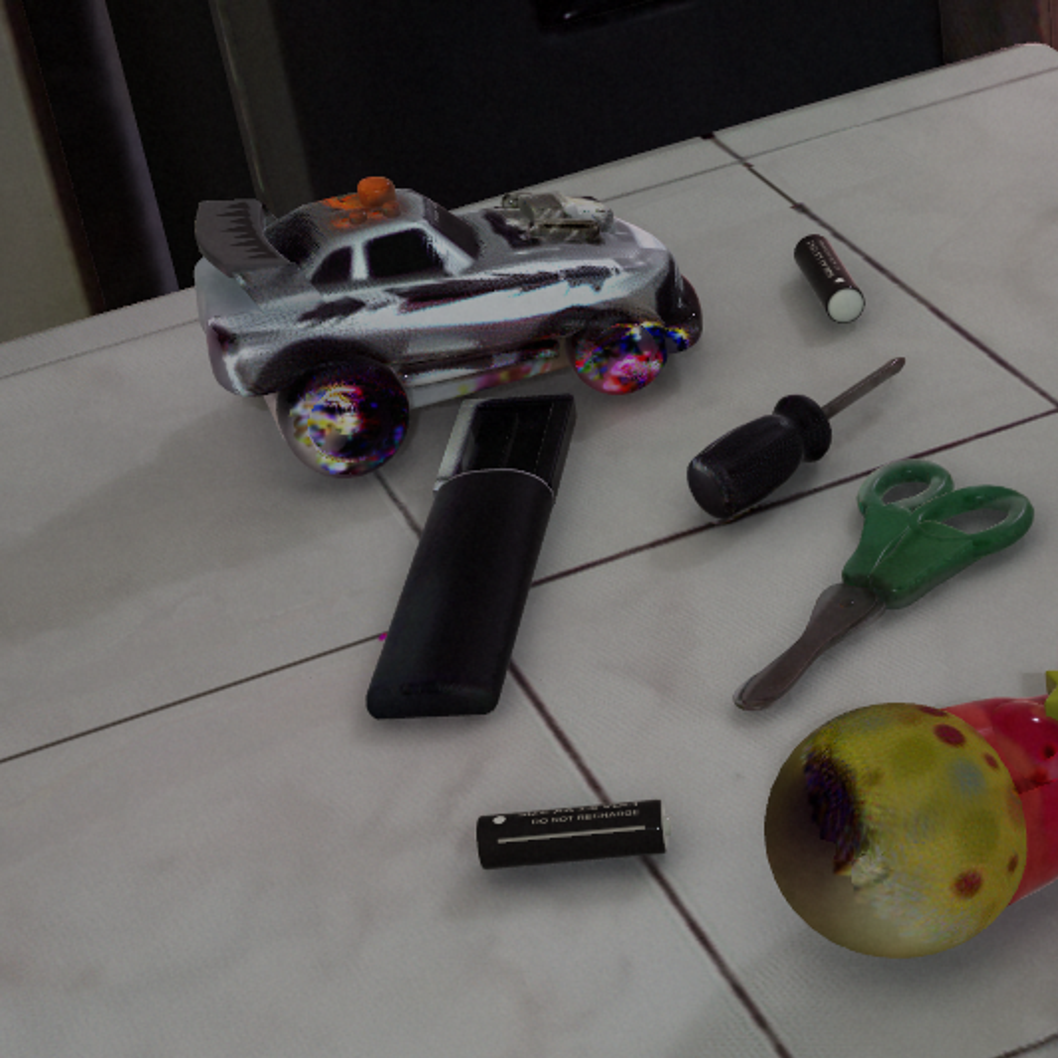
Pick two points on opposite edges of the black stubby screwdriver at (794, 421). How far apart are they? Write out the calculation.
Actual span ~ 2.3 cm
Edge pixels: (779, 399), (819, 459)
Span in the image = sqrt((819 - 779)**2 + (459 - 399)**2) = 72 px
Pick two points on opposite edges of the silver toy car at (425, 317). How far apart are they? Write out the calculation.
Actual span ~ 16.6 cm
Edge pixels: (208, 349), (688, 280)
Span in the image = sqrt((688 - 208)**2 + (349 - 280)**2) = 485 px
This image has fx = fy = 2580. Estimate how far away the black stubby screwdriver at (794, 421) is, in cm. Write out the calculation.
Depth = focal length * actual span / span in the image = 2580 * 2.3 / 72 = 82.4 cm
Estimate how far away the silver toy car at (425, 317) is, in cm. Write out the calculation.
Depth = focal length * actual span / span in the image = 2580 * 16.6 / 485 = 88.3 cm
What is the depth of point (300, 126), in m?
1.976
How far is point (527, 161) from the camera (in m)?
2.062
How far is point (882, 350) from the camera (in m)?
0.881
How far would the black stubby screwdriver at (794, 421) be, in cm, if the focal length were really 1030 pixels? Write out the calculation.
Depth = focal length * actual span / span in the image = 1030 * 2.3 / 72 = 32.9 cm
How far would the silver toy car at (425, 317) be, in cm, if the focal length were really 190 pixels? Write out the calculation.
Depth = focal length * actual span / span in the image = 190 * 16.6 / 485 = 6.5 cm
